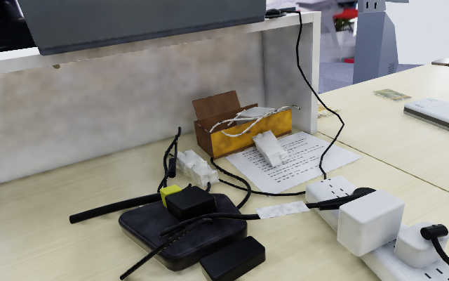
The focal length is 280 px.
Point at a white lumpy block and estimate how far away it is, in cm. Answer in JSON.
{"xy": [187, 161], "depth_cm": 49.1}
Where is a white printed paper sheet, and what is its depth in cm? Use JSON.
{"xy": [276, 180], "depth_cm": 45.0}
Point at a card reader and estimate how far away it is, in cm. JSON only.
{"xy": [437, 107], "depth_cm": 57.9}
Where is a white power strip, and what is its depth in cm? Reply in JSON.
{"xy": [366, 216], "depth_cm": 25.8}
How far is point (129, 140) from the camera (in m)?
0.625
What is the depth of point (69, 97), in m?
0.545
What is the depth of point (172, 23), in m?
0.356
